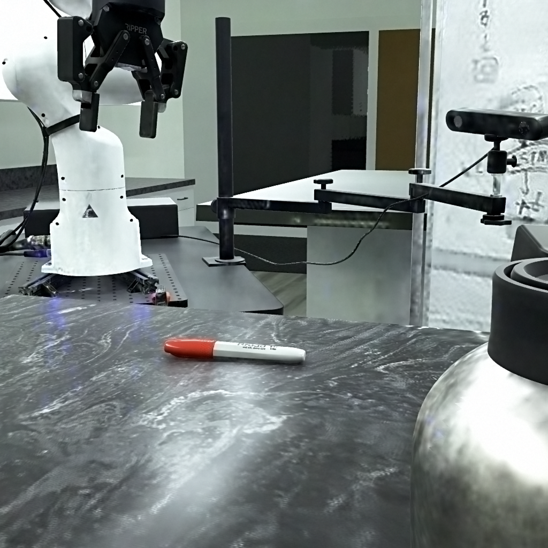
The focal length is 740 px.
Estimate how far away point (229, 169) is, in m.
1.528
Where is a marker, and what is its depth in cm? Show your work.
Position in the image: (243, 354)
Edge pixels: (213, 349), (305, 355)
Size in the image = sqrt((305 - 213)^2 + (355 - 349)^2) = 92 px
True size: about 8.9 cm
Distance from the camera = focal length * true size / size in the image = 740 * 8.9 / 92 = 71.6 cm
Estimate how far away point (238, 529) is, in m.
0.419
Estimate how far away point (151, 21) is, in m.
0.753
